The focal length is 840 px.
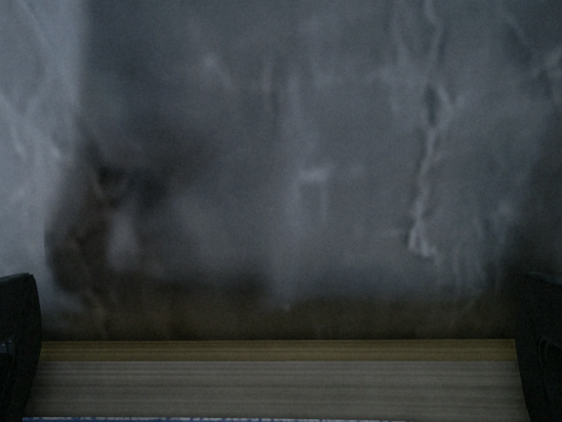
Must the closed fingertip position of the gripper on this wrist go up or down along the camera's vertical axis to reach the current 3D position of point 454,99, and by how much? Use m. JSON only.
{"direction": "up", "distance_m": 0.036}

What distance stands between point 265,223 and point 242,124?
0.02 meters

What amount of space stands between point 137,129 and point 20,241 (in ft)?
0.11

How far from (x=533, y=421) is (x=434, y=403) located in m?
0.02

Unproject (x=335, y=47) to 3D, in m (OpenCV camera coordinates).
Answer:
(0.009, -0.027, 0.137)

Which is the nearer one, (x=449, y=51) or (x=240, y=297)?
(x=449, y=51)

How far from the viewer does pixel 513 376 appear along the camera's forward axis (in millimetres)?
150

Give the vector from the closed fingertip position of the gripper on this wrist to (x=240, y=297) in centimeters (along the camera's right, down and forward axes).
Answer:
(-0.8, 0.0, 1.4)

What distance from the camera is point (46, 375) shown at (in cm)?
15.2

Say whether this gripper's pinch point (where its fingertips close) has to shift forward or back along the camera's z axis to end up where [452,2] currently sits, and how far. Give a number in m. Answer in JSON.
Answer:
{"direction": "back", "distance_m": 0.018}

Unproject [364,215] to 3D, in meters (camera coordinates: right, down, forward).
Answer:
(0.015, 0.001, 0.153)

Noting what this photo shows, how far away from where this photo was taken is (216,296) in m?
0.16

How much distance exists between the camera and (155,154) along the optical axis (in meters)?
0.15

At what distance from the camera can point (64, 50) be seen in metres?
0.14

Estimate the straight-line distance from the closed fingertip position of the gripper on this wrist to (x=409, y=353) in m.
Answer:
0.03

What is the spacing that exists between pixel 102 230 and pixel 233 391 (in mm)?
38

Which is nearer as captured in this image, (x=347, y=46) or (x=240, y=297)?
(x=347, y=46)

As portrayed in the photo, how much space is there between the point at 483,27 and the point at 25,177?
0.08 m

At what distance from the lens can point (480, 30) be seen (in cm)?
13.5

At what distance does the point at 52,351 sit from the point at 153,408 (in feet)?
0.11

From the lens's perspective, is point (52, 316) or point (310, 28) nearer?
point (310, 28)

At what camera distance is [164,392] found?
148 mm

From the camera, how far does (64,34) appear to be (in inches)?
5.37

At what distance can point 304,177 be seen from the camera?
0.490 feet

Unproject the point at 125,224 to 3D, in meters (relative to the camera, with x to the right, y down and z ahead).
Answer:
(-0.029, 0.002, 0.155)
